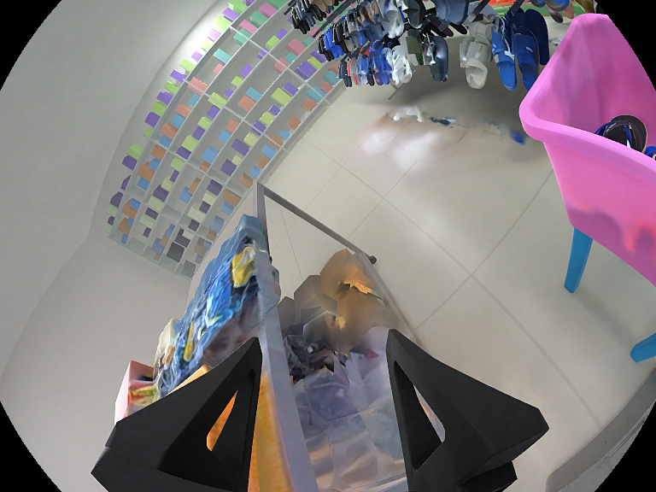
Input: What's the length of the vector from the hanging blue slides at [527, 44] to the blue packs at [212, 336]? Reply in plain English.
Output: Measured point to point, the hanging blue slides at [527, 44] and the blue packs at [212, 336] are 120.7 centimetres apart.
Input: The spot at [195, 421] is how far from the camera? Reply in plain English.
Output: The camera depth at the spot at [195, 421] is 4.6 centimetres.
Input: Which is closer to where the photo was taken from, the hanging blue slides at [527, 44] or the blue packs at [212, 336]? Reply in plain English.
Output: Depth-wise, of the hanging blue slides at [527, 44] and the blue packs at [212, 336], the nearer is the blue packs.
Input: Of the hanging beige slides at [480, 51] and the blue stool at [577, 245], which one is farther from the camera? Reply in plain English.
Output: Measured from the camera, the farther of the blue stool at [577, 245] and the hanging beige slides at [480, 51] is the hanging beige slides.
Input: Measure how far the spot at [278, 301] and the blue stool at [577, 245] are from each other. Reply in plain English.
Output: The straight-line distance between the spot at [278, 301] and the blue stool at [577, 245] is 67.5 centimetres.
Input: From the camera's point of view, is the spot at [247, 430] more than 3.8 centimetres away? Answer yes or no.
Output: yes
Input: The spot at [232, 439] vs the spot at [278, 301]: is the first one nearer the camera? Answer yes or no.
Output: yes
